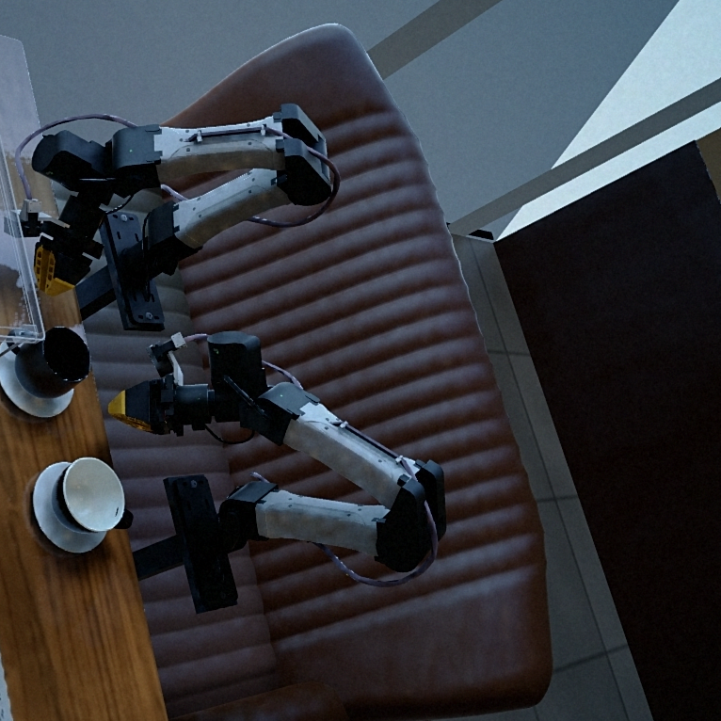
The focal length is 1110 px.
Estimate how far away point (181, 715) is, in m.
2.021
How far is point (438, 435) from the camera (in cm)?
220.6
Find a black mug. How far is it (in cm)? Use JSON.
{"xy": [49, 373], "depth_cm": 151.7}
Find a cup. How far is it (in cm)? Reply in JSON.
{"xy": [100, 502], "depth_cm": 156.2}
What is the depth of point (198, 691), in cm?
204.9
